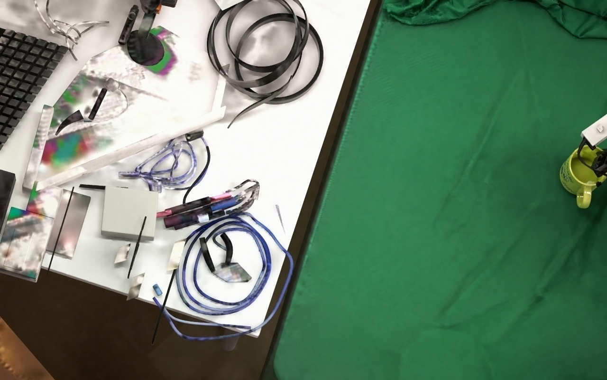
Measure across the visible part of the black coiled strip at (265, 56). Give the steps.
Physical span: about 23.2 cm
Edges: (215, 69), (321, 42)
Span in the image = sqrt((321 - 215)^2 + (69 - 42)^2) = 109 px
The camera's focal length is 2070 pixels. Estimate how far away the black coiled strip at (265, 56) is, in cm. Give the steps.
Distance from the camera = focal length * physical span / span in the image = 2070 * 23.2 / 109 = 440.6 cm
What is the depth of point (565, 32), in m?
4.403
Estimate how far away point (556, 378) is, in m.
4.232
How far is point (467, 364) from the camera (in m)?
4.202
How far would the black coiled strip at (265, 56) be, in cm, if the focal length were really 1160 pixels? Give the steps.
Distance from the camera = focal length * physical span / span in the image = 1160 * 23.2 / 109 = 246.9 cm
